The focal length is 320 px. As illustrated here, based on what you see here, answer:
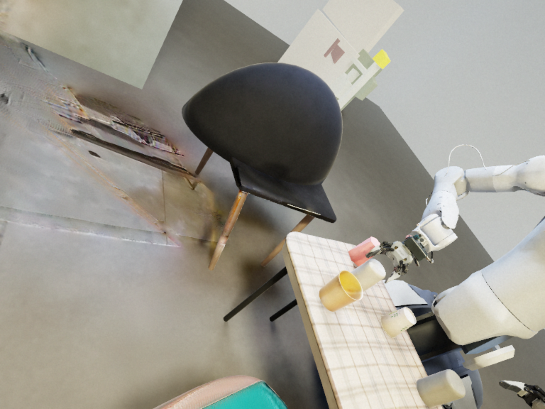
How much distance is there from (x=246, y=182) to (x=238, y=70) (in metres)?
0.41

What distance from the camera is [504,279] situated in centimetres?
96.6

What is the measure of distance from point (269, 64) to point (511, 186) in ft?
3.04

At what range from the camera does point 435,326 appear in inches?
54.95

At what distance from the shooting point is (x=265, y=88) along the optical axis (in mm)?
1132

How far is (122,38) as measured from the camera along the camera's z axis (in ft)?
5.40

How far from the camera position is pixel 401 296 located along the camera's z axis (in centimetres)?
142.9

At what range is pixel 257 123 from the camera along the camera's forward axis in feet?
3.78

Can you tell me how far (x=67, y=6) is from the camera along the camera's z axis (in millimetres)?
1485

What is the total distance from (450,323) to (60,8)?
205.7 cm

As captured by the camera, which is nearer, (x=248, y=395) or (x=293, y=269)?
(x=248, y=395)

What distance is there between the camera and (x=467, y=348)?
102.7 cm

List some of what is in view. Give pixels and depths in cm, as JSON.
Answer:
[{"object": "stool", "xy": [218, 385], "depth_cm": 63.1}, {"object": "tan cup", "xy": [334, 292], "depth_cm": 85.3}, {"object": "paper cup", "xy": [393, 319], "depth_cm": 96.5}]

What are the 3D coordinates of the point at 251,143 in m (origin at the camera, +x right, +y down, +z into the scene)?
(-0.076, -0.224, 1.178)

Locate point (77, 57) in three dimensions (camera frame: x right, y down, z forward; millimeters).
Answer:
(-1001, -757, 1661)

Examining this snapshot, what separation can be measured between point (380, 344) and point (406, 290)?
66.3cm

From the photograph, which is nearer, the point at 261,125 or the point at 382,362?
the point at 382,362

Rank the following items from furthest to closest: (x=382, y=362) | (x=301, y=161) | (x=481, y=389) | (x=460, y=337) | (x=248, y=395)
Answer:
(x=481, y=389) > (x=301, y=161) > (x=460, y=337) > (x=382, y=362) > (x=248, y=395)
